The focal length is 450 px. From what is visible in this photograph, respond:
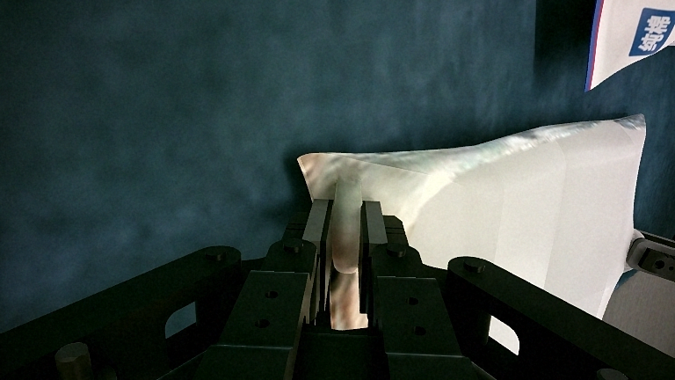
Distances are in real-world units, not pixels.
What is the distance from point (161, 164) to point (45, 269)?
42 mm

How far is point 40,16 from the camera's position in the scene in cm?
10.9

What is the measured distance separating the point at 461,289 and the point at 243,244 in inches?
3.29

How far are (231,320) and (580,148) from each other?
0.717 feet

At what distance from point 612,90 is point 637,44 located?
0.236 feet

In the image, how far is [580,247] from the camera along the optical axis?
10.02 inches

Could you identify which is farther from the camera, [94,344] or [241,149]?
[241,149]

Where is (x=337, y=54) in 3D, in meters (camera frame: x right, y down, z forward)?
(0.000, -0.048, 0.162)

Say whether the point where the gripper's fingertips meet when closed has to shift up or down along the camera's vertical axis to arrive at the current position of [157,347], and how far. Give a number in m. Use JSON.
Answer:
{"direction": "down", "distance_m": 0.017}

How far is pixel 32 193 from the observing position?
11.8 centimetres

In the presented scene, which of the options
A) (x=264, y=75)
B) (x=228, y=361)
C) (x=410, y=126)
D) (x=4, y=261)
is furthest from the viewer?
(x=410, y=126)

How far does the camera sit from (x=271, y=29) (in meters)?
0.145

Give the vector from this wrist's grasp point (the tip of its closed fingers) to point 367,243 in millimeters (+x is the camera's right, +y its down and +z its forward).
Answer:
(5, -1, -32)

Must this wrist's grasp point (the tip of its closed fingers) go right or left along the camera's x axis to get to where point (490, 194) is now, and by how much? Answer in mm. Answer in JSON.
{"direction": "right", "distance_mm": 56}

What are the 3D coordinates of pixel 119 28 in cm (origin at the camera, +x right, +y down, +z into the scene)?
(-5.7, -4.2, 12.0)

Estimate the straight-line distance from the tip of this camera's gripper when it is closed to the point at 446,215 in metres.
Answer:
0.041

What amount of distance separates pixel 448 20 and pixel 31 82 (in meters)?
0.151

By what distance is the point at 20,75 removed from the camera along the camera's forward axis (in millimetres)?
110

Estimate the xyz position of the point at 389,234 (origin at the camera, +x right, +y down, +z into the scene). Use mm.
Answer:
(16, 13, 138)

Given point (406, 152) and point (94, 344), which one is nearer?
point (94, 344)

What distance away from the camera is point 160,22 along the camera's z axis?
4.92 inches

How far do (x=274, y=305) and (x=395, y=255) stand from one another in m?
0.040

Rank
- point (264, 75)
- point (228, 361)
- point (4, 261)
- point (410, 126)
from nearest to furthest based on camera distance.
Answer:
1. point (228, 361)
2. point (4, 261)
3. point (264, 75)
4. point (410, 126)

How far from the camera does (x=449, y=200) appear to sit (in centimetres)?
16.7

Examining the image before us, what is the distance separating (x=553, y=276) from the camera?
24.8 cm

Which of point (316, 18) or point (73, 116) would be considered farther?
point (316, 18)

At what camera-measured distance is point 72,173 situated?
0.401ft
